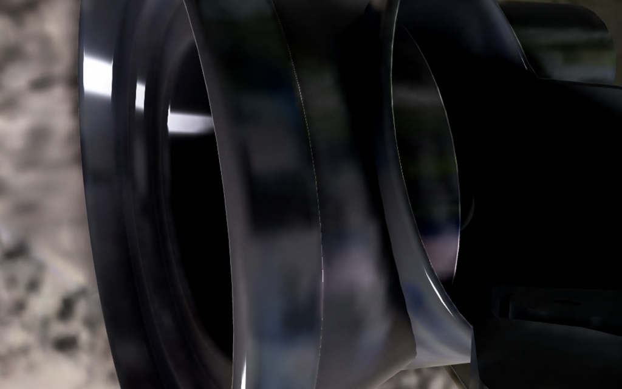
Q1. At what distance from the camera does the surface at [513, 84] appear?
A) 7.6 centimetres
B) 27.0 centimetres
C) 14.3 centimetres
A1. C

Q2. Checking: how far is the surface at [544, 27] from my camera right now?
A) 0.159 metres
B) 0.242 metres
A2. A

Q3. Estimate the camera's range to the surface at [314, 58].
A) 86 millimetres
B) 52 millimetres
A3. A

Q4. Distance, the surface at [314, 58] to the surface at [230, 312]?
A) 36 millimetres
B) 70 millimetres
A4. B

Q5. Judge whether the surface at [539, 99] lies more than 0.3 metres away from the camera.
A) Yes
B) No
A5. B

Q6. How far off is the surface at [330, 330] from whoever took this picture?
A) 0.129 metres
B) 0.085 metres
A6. B

